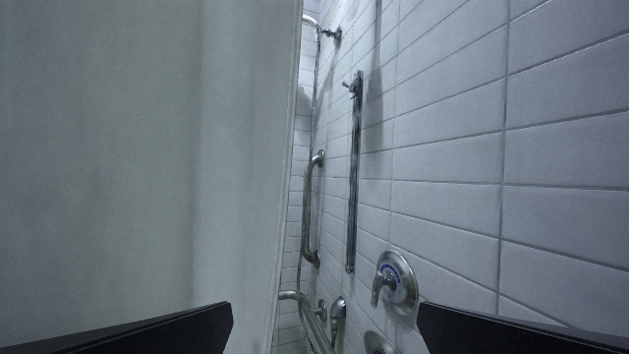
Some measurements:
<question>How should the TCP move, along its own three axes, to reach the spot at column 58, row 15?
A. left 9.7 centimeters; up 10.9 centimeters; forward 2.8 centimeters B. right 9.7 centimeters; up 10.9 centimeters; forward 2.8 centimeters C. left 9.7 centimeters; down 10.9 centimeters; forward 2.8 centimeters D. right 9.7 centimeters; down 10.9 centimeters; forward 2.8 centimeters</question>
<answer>A</answer>
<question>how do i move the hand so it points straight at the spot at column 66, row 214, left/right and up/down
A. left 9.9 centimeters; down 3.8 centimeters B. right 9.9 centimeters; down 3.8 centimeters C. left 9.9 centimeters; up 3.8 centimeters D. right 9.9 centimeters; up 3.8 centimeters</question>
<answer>C</answer>
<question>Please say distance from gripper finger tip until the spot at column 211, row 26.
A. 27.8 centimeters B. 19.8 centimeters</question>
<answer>B</answer>
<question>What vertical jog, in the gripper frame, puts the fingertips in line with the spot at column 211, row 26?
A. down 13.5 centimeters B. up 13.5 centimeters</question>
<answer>B</answer>
